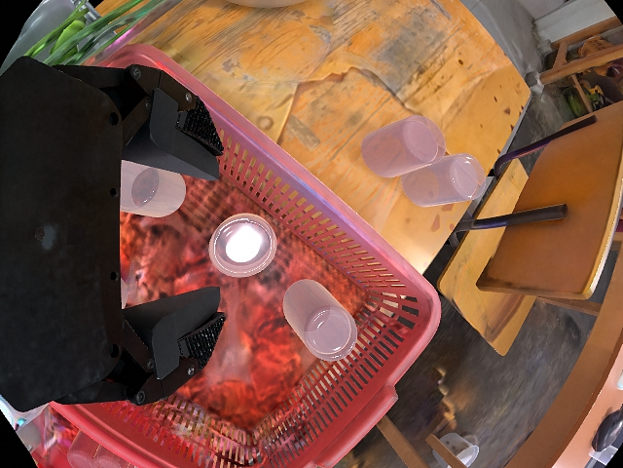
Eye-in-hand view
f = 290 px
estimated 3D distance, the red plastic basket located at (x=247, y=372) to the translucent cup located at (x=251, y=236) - 18.9 centimetres
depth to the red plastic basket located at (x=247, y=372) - 31.4 centimetres
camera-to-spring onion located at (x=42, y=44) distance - 14.8 centimetres
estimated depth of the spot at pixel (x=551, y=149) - 36.5 centimetres
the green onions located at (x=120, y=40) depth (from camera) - 15.0 centimetres
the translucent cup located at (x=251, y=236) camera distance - 22.2 centimetres
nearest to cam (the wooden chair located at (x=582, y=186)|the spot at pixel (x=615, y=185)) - the spot at pixel (x=615, y=185)
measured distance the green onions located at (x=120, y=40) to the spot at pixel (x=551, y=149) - 59.4 centimetres
